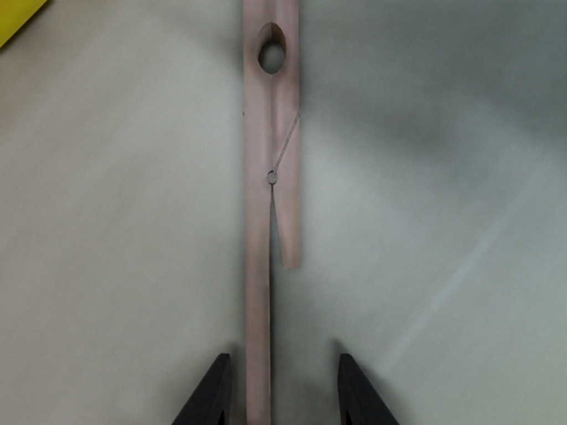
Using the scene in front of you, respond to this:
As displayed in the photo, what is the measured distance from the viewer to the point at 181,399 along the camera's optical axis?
123 mm

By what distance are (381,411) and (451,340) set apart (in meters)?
0.058

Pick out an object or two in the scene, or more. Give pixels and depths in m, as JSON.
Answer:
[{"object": "wooden test tube holder", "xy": [270, 113], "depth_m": 0.110}]

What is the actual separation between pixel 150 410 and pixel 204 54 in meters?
0.127

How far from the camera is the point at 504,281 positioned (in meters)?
0.124

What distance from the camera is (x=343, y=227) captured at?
0.123m

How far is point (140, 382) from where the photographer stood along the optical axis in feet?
0.404

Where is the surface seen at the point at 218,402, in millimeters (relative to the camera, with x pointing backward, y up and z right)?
(-90, -49, -17)

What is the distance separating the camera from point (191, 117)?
0.399 feet

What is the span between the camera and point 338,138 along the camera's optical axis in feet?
0.401

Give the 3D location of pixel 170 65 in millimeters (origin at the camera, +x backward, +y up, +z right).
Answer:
(-121, 51, -40)

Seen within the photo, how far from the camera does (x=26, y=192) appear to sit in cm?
12.2

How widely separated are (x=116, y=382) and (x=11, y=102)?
10.5 centimetres

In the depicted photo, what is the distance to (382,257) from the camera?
123mm

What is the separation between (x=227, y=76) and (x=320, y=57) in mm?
33
